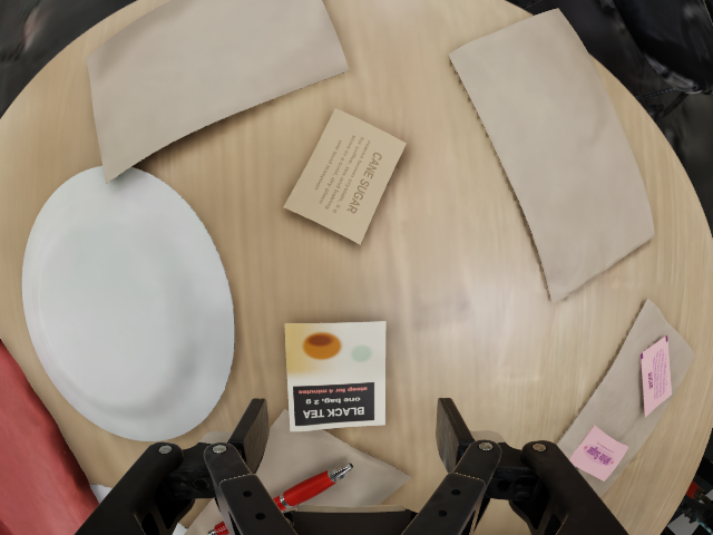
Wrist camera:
Any idea how far the beige paper @ (253, 42) is from the spot at pixel (650, 21)? Use centimetres.
81.6 cm
Distance of the beige paper @ (253, 42) from the lens? Use centimetres.
17.0 cm
Find the depth of the spot at pixel (650, 21). Use centimetres.
41.7 cm
